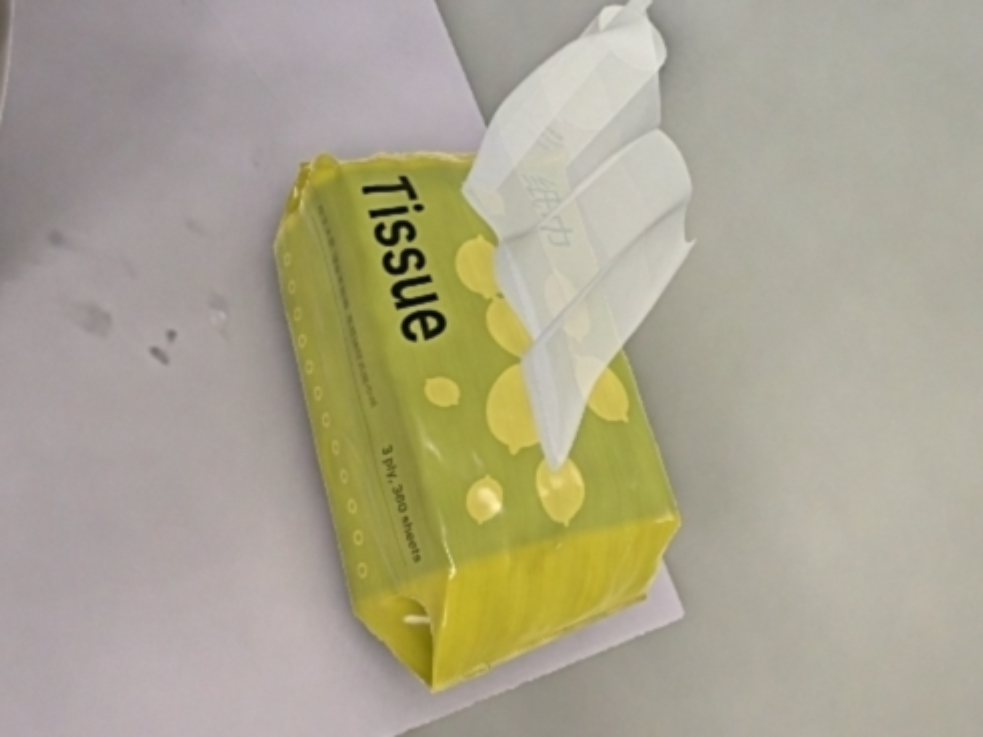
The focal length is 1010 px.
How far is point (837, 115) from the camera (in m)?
0.346
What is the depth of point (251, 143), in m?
0.432
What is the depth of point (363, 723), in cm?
34.2
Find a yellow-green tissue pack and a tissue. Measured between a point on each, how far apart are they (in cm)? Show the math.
Yellow-green tissue pack: pixel (437, 457), depth: about 32.5 cm
Tissue: pixel (605, 153), depth: about 32.0 cm
Offset across the image: about 11.1 cm
Depth offset = 32.5 - 32.0 = 0.5 cm
Total distance = sqrt(offset across the image^2 + depth offset^2) = sqrt(11.1^2 + 0.5^2) = 11.1 cm
